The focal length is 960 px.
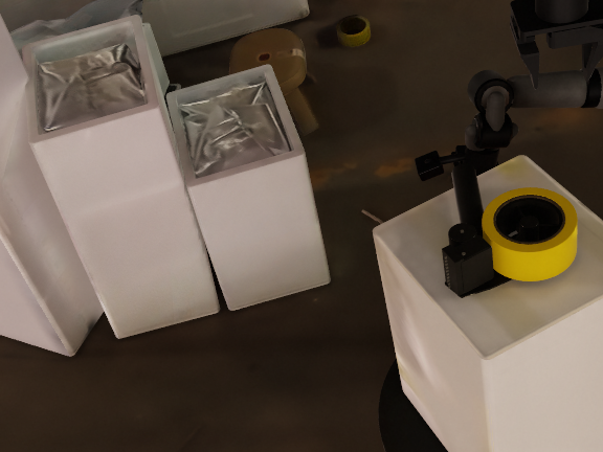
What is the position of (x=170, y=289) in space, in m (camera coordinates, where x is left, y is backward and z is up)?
(0.302, -2.200, -0.146)

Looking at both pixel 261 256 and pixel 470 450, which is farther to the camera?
pixel 261 256

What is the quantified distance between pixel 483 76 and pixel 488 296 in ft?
1.848

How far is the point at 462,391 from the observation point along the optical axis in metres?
1.142

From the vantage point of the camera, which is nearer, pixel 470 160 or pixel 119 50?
pixel 470 160

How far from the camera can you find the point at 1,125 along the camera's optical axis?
1917mm

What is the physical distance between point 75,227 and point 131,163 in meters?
0.201

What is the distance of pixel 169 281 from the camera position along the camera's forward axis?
2181 millimetres

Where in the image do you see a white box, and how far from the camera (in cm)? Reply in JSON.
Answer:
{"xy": [288, 204], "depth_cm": 208.0}

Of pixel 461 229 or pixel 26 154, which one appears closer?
pixel 461 229

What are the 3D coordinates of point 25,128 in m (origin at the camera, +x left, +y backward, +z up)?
(0.573, -1.984, 0.203)

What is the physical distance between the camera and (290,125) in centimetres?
206.3

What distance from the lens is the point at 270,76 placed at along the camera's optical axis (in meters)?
2.194

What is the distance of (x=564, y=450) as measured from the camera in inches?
48.15

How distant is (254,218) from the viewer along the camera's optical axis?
6.841 ft

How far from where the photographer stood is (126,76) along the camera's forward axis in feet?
6.386

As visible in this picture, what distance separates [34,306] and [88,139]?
499 mm

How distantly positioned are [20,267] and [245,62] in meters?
0.941
